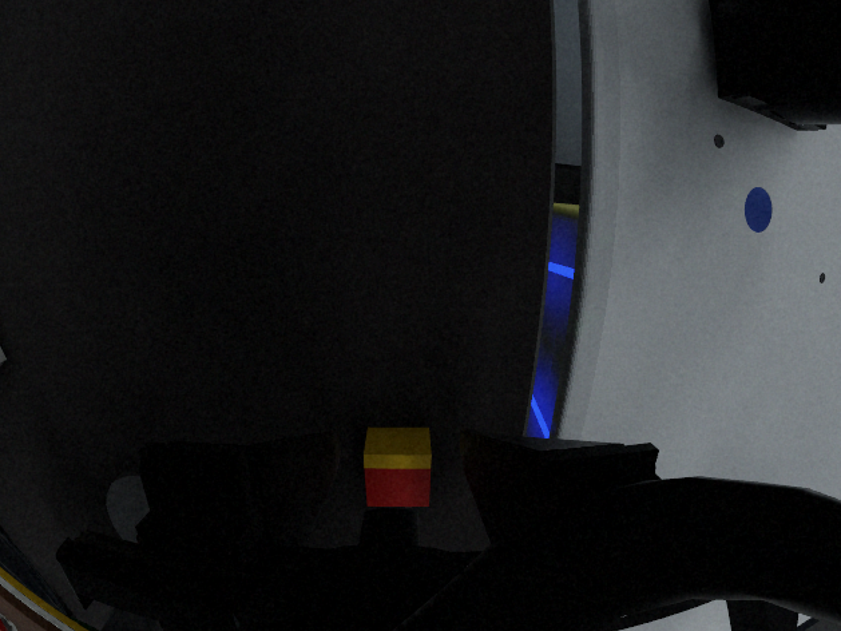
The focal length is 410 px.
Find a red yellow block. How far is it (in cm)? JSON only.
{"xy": [397, 485], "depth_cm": 15.8}
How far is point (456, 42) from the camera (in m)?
0.115
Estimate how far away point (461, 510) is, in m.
0.189
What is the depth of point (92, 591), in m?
0.065
